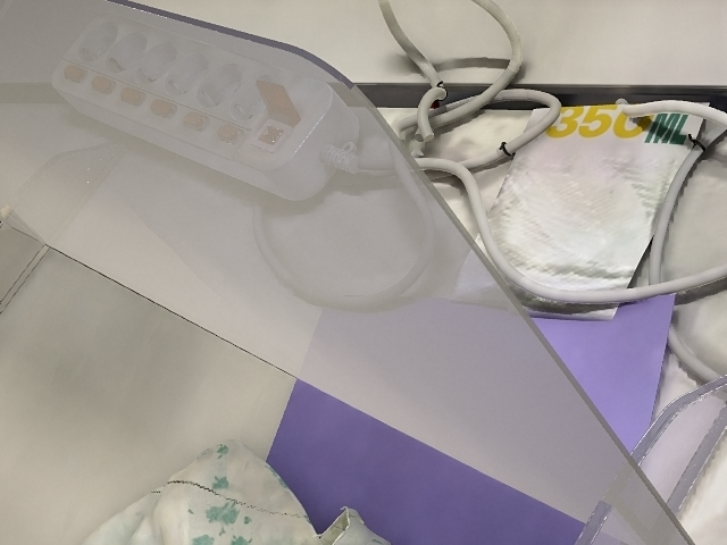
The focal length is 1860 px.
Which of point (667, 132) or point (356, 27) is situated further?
point (356, 27)

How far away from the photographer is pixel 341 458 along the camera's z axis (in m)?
1.11

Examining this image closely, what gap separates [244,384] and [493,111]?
9.42 inches

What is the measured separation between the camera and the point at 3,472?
127.6 centimetres

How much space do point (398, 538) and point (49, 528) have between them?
11.07 inches

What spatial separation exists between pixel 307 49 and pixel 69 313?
257 millimetres

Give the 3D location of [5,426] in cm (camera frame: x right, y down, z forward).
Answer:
(-25.2, 10.8, 130.3)

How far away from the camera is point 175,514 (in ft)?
3.61

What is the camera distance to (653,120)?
1117mm

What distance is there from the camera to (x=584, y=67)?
3.881 feet

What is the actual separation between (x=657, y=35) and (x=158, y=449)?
41.4cm

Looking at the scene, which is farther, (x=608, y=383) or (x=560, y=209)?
(x=560, y=209)

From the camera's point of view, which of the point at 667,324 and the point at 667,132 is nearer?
the point at 667,324

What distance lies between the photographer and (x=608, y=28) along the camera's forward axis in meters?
1.19

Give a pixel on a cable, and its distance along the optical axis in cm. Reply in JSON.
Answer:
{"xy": [541, 290], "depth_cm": 106.7}

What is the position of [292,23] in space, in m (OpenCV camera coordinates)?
(-0.053, -0.185, 1.376)

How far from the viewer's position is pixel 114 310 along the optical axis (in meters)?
1.31

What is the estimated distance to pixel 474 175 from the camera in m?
1.19

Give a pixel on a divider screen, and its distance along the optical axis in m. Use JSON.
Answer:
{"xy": [406, 313], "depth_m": 0.873}
